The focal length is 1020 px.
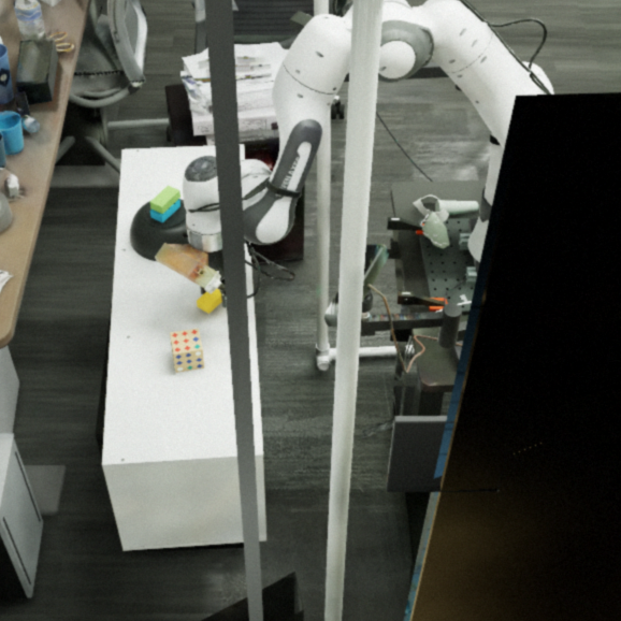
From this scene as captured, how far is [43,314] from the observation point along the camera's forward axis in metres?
3.259

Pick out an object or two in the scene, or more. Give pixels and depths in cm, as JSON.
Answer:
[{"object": "dark carton", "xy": [31, 80], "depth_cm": 269.3}, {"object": "water bottle", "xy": [30, 25], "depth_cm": 284.0}, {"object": "light wood cube", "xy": [189, 351], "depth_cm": 197.7}]

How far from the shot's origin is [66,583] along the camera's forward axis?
2625 millimetres

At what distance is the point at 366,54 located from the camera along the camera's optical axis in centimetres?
117.4

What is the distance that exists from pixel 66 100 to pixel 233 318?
2.235m

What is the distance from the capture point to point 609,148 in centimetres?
69.8

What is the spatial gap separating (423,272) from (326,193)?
1.984ft

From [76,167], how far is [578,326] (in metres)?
3.102

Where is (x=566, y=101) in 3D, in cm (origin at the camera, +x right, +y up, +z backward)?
(16.8, 13.7, -66.8)

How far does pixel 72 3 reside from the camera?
3069mm

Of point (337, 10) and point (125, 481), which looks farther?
point (337, 10)

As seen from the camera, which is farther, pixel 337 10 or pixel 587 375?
pixel 337 10

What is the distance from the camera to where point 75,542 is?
2.707 metres

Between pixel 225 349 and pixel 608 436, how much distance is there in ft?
3.793

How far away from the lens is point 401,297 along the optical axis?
80.55 inches

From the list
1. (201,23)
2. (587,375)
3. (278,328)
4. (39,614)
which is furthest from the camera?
(201,23)

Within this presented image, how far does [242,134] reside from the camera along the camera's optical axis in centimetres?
300.2

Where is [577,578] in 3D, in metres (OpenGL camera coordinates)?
(0.332, -0.333, -1.265)
